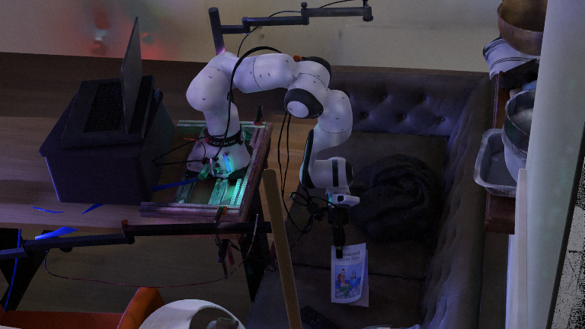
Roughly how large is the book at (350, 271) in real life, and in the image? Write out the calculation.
Actual span ≈ 20.2 cm
Opposite edges: (350, 245), (350, 305)
Apparent span = 305 - 245 = 60 px
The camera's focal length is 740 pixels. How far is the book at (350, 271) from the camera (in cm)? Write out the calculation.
Depth = focal length · actual span / apparent span = 740 · 20.2 / 60 = 249.1 cm
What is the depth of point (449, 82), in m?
3.08
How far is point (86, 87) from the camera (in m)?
2.69
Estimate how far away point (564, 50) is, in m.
1.10
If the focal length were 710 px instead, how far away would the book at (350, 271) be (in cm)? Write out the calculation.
Depth = focal length · actual span / apparent span = 710 · 20.2 / 60 = 239.0 cm
